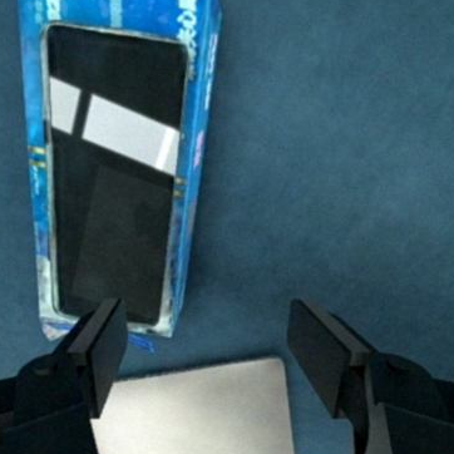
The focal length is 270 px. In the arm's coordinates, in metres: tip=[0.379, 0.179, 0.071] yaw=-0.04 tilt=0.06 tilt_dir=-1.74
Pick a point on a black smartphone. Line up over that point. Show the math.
Black smartphone: at (116, 102)
Going straight down, the gripper lands at: (198, 241)
Offset right in the image: about -0.047 m
Offset up in the image: about 0.089 m
Image right, in the arm's axes = (cos(yaw), sin(yaw)) = (cos(-0.04), sin(-0.04)) = (0.999, -0.040)
Image up, in the arm's axes = (-sin(yaw), cos(yaw)) = (0.040, 0.999)
Move = offset right * image right + offset up * image up = -0.047 * (0.999, -0.040) + 0.089 * (0.040, 0.999) = (-0.043, 0.091) m
Target = tip + move = (0.379, 0.179) + (-0.043, 0.091) = (0.336, 0.270) m
Distance to move = sqrt((-0.043)^2 + 0.091^2) = 0.101 m
Already lined up (within 0.02 m)? 0.101 >= 0.02, so no
